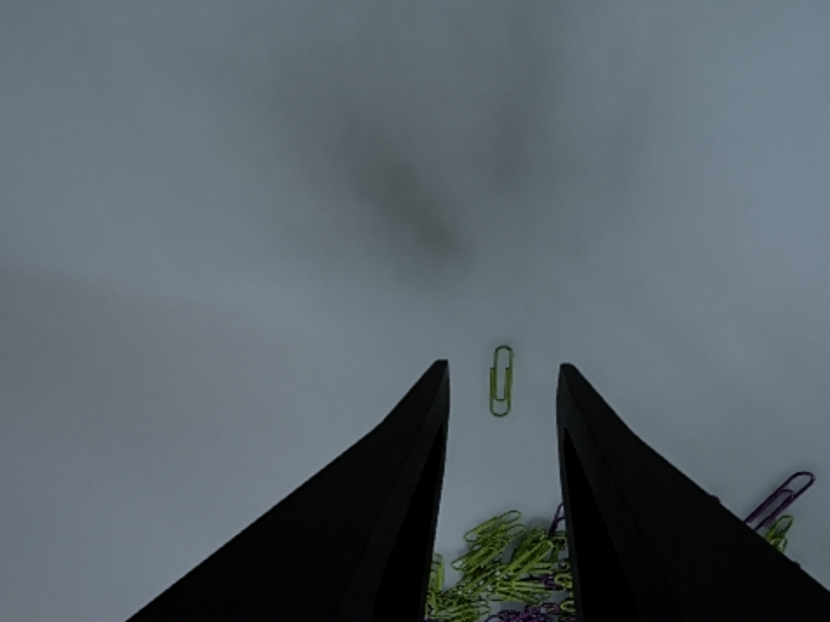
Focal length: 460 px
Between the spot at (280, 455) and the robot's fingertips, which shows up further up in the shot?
the robot's fingertips
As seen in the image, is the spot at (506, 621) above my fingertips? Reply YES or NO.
NO
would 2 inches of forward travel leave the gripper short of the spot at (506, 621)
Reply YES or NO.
NO
